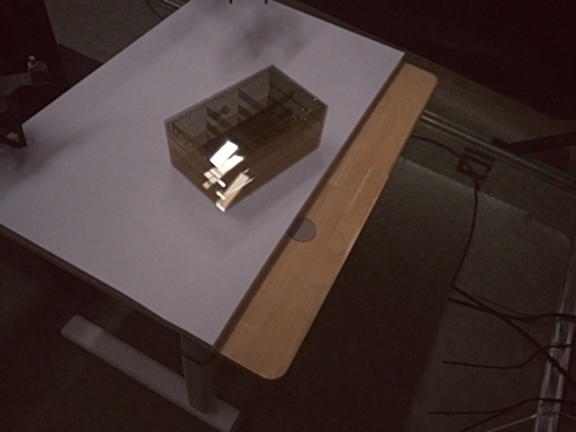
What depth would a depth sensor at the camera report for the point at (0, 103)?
71.8 centimetres
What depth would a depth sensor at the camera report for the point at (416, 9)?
181.3 centimetres
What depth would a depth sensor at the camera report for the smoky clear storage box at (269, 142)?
75.0 centimetres
